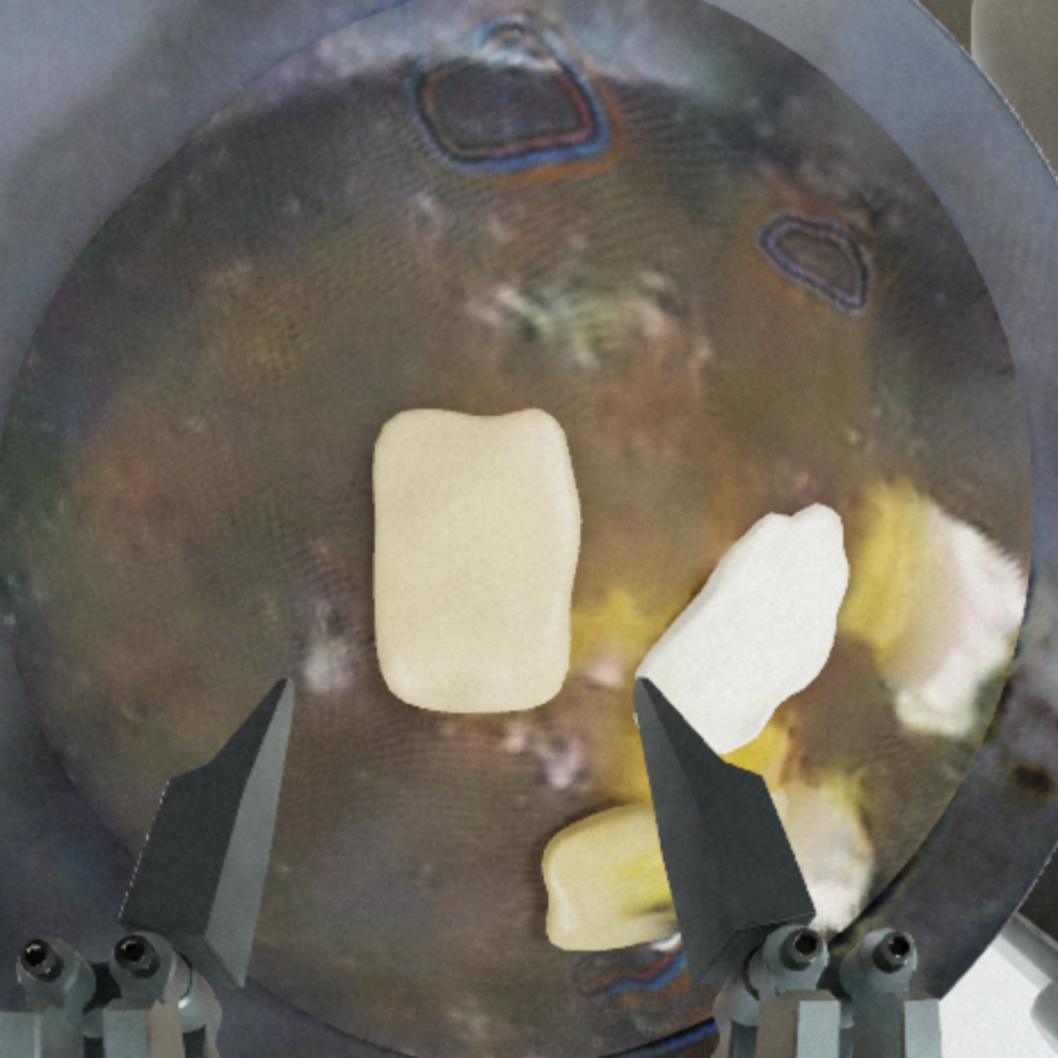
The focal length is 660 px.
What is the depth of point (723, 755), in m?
0.159
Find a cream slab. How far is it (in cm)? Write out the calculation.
Location: (458, 574)
Edges: (476, 416), (476, 712)
Size in pixels = 712 - 416 = 296 px
True size: about 7.3 cm
Distance from the camera = focal length * true size / size in pixels = 660 * 7.3 / 296 = 16.3 cm
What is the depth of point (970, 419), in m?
0.152
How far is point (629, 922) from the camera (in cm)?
15.2
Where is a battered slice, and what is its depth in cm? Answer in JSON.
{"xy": [782, 560], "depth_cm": 15.7}
